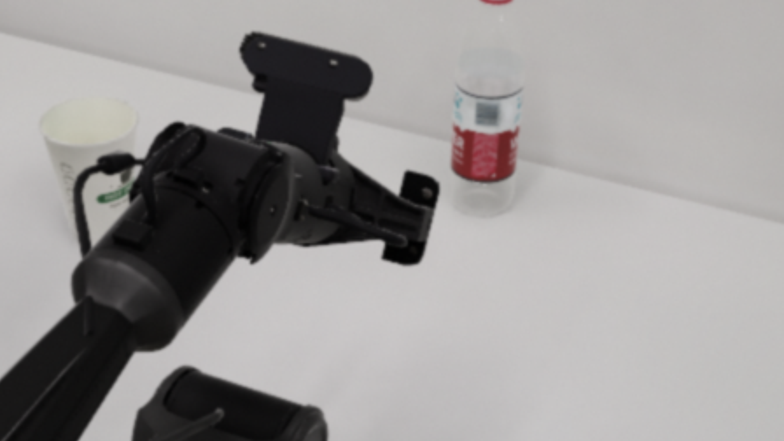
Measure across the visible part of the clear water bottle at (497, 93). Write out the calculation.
Actual size ≈ 6.0 cm
Opposite edges: (455, 91), (523, 95)
Size in pixels = sqrt((523 - 455)^2 + (95 - 91)^2) = 68 px
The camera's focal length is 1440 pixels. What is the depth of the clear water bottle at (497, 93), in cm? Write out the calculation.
Depth = focal length * actual size / size in pixels = 1440 * 6.0 / 68 = 127.1 cm
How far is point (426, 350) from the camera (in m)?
1.197
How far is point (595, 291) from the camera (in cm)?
126.3
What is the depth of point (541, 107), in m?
1.415
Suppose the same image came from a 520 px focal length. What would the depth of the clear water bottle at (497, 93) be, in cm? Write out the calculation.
Depth = focal length * actual size / size in pixels = 520 * 6.0 / 68 = 45.9 cm
